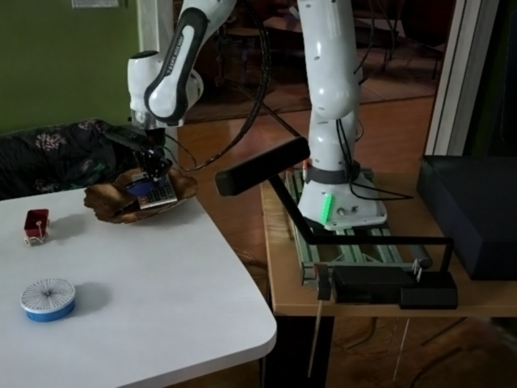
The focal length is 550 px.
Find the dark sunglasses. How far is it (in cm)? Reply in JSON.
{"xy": [132, 188], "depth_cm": 143.0}
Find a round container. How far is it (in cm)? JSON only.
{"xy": [56, 288], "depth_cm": 111.6}
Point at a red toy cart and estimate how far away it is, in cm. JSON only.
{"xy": [32, 229], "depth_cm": 128.2}
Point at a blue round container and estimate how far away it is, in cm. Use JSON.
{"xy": [48, 317], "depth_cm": 106.9}
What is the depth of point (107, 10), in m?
1.921
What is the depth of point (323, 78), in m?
1.123
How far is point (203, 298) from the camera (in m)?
1.158
